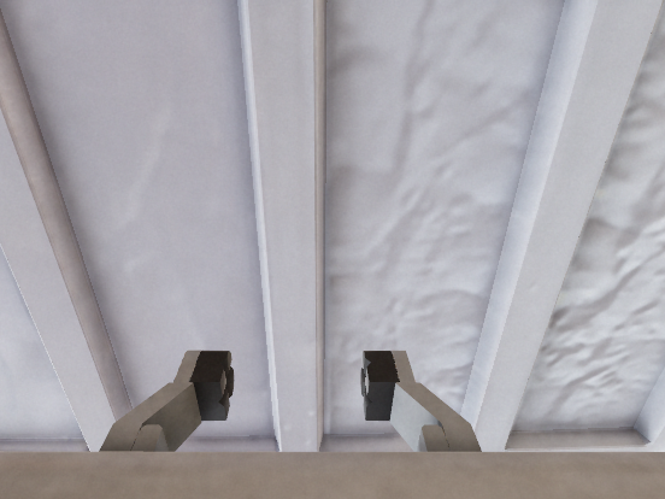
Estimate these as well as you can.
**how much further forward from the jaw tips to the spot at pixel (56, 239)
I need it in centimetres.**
To be level with the spot at pixel (56, 239), the gripper must still advance 7.8 centimetres.

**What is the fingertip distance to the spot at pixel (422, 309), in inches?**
Measured from the fingertips, the spot at pixel (422, 309) is 4.7 inches away.

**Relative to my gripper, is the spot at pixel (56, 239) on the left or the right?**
In the photo, the spot at pixel (56, 239) is found to the left of the gripper.

